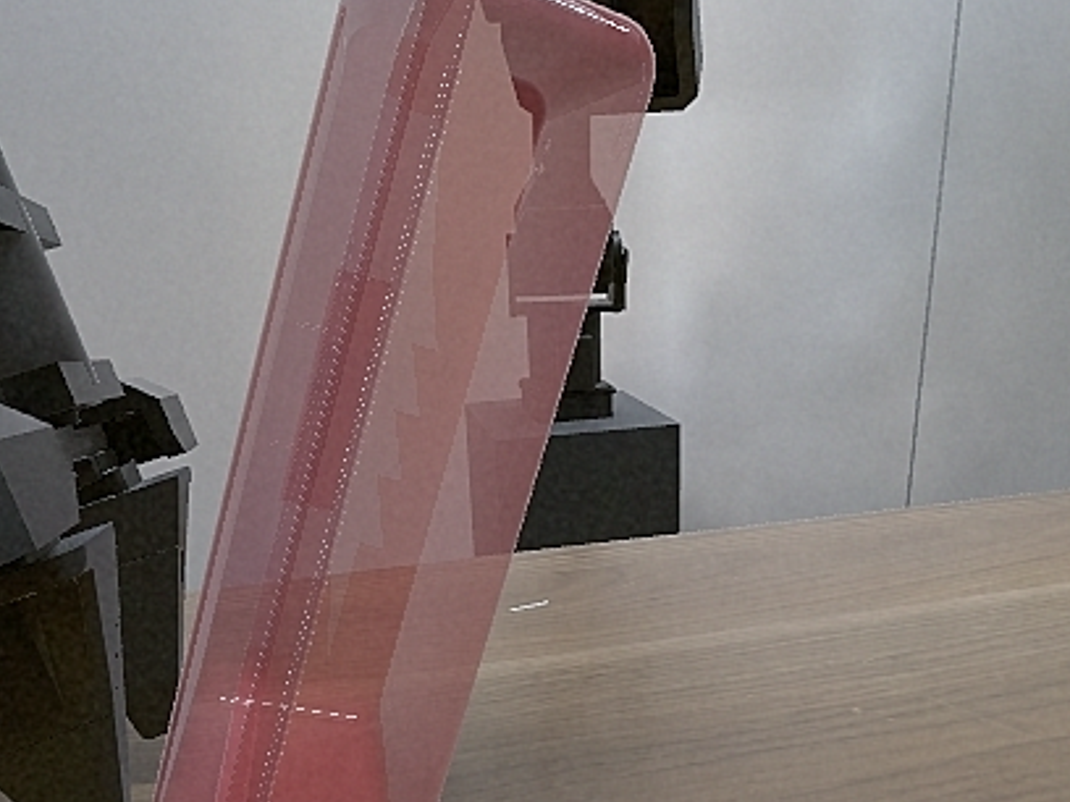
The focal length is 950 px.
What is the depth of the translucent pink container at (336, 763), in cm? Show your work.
Real span: about 5.5 cm
Edges: (239, 422), (531, 492)
Span in pixels = sqrt((531 - 239)^2 + (492 - 422)^2) = 300 px
Depth = focal length * real span / span in pixels = 950 * 5.5 / 300 = 17.4 cm
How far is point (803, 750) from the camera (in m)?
0.280
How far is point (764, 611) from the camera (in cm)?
37.4
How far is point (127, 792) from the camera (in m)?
0.208
